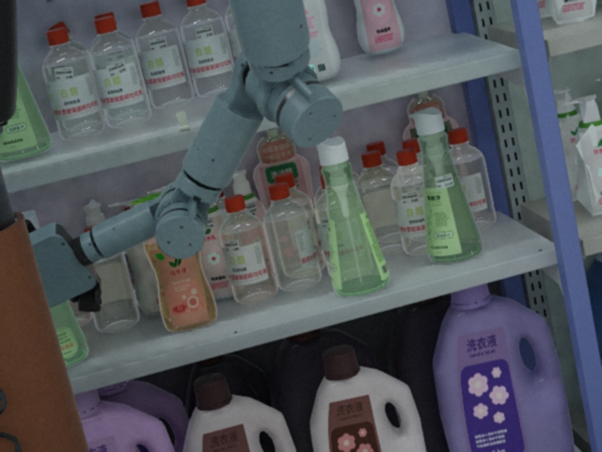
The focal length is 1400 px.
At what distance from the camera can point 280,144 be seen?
7.397 ft

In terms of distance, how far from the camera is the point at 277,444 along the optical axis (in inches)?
83.75

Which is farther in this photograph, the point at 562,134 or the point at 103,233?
the point at 562,134

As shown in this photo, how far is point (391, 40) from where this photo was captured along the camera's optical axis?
2227mm

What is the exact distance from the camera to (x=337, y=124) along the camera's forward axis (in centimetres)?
168.3

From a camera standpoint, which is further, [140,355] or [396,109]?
[396,109]

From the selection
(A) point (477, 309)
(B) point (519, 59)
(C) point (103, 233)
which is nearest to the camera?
(C) point (103, 233)

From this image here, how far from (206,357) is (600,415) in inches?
23.59

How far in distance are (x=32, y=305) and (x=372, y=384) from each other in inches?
28.71

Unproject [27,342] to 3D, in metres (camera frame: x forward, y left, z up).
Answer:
(1.521, 0.297, -0.126)

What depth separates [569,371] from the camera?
2.453m

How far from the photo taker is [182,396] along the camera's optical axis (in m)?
2.368

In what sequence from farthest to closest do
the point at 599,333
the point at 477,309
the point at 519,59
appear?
the point at 599,333 > the point at 477,309 > the point at 519,59

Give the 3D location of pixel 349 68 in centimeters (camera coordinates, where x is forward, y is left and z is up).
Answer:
(219.1, -7.6, 24.6)

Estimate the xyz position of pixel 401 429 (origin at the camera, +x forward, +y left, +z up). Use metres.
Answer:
(2.160, -0.155, -0.314)

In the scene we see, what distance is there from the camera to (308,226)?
215.0cm

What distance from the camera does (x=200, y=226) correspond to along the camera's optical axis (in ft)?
5.826

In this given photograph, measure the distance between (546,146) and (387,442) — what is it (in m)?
0.512

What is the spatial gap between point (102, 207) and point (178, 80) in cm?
25.5

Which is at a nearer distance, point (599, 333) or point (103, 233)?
point (103, 233)

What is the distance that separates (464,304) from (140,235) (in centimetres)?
55.2

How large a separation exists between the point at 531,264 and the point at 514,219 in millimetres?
301

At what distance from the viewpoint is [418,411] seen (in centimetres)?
226.1
